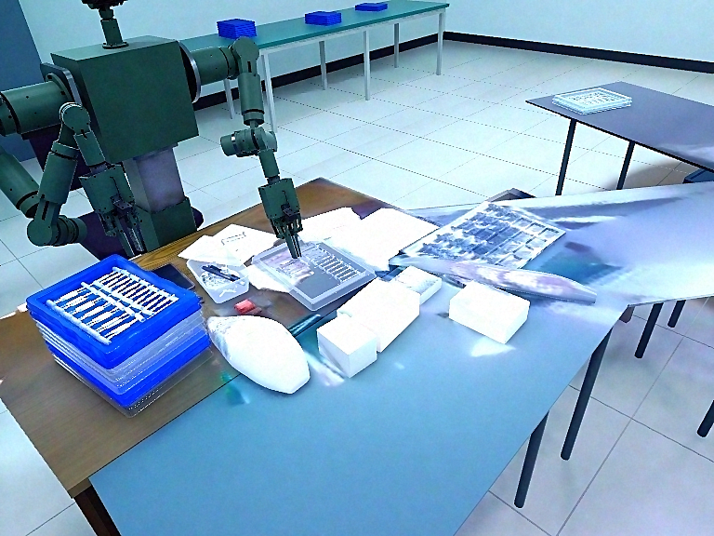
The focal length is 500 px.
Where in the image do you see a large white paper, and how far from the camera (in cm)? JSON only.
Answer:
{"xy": [383, 235], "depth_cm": 159.5}

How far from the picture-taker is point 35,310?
1.073 meters

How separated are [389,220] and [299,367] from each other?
28.75 inches

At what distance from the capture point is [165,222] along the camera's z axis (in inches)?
65.63

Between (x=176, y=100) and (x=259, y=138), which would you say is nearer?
(x=259, y=138)

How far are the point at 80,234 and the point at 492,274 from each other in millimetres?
1097

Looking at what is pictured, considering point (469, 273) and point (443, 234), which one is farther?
point (443, 234)

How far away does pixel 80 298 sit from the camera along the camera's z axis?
111.1 cm

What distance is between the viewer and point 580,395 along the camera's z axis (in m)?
1.628

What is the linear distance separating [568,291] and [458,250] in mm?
341

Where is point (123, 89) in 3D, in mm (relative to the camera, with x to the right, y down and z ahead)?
(-652, -496, 1405)

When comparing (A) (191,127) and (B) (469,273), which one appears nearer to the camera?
(B) (469,273)

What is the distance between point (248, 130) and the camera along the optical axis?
136.3 cm

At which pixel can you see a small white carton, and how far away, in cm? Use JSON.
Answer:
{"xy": [361, 348], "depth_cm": 109.2}

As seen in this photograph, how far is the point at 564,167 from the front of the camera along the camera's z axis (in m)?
2.684

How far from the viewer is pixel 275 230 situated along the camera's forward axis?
57.46 inches

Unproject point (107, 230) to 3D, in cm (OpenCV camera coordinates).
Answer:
(-63.3, -9.5, 127.8)

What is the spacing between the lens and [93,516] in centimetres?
101.2

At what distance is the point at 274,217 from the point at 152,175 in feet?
1.539
